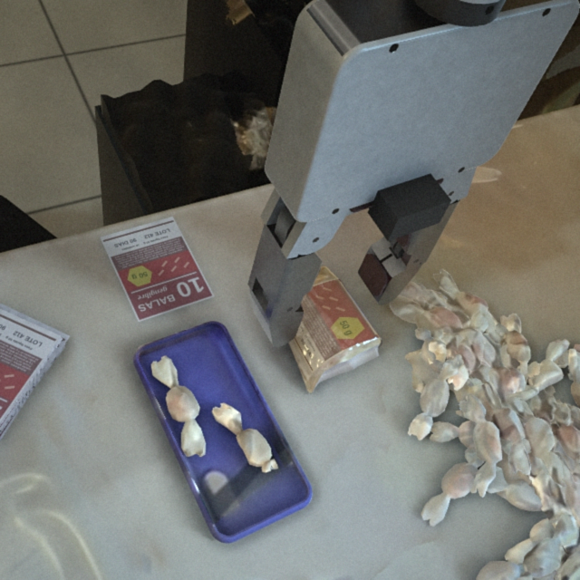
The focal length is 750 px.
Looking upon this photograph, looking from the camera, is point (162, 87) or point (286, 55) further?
point (286, 55)

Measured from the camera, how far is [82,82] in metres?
1.84

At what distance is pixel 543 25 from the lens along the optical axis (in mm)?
388

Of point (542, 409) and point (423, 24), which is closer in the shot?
point (423, 24)

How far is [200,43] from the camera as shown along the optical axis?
1571 millimetres

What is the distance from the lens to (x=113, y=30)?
6.434 ft

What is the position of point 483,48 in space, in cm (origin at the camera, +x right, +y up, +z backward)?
(9.8, 12.2, -37.8)

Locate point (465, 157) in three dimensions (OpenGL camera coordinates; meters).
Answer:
(0.109, 0.083, -0.465)

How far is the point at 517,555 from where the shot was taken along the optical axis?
0.54 m

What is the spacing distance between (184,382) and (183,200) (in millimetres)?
649

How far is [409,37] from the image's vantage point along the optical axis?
13.48 inches

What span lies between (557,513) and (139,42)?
1723 mm

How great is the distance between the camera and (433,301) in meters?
0.65

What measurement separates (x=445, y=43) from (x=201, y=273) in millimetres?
333

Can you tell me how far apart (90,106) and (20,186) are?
29.2 cm

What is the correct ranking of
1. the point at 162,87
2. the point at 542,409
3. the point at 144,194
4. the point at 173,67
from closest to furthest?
the point at 542,409
the point at 144,194
the point at 162,87
the point at 173,67

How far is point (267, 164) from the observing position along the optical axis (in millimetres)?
431

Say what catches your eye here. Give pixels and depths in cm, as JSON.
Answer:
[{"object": "red label card", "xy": [146, 255], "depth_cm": 63.8}, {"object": "black bin", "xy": [123, 191], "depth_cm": 128.9}]
